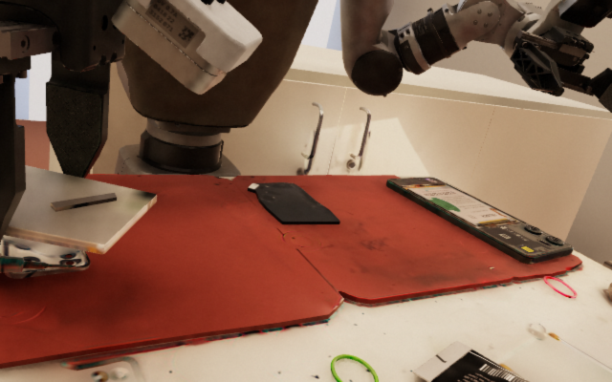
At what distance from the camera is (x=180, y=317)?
0.244 metres

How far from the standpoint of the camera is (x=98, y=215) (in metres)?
0.229

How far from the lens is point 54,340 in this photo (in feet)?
0.696

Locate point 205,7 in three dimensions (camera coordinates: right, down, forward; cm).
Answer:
(-3.6, -6.6, 18.1)

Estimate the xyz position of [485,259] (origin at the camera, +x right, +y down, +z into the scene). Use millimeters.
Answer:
(137, 52, 386)

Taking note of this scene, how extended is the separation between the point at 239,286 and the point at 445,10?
1.528 ft

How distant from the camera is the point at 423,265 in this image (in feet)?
1.157

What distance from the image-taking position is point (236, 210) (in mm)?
376

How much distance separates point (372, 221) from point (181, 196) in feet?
0.500

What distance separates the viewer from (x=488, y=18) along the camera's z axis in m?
0.582

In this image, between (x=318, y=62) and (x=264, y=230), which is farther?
(x=318, y=62)

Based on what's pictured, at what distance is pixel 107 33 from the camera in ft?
0.658

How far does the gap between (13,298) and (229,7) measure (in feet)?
0.535

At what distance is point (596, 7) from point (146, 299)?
50.6 centimetres

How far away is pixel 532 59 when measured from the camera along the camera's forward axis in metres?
0.476

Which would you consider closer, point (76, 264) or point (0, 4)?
point (0, 4)

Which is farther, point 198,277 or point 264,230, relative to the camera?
point 264,230
